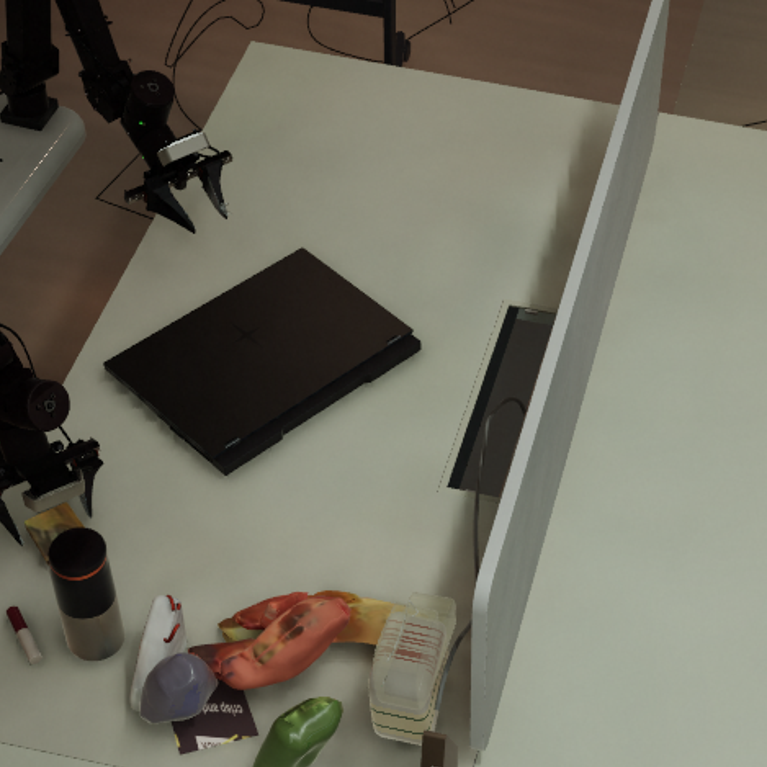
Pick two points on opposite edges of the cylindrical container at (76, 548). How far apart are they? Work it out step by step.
Actual size: about 6.8 cm
Edge pixels: (57, 600), (115, 587)
Size in the image = sqrt((115 - 57)^2 + (600 - 587)^2) = 59 px
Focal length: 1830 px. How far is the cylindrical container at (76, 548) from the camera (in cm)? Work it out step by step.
Depth = focal length * actual size / size in the image = 1830 * 6.8 / 59 = 210.9 cm
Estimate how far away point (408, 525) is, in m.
2.403
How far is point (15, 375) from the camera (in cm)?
221.9
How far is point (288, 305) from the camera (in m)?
2.622
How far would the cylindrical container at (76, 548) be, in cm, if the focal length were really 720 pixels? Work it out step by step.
Depth = focal length * actual size / size in the image = 720 * 6.8 / 59 = 83.0 cm
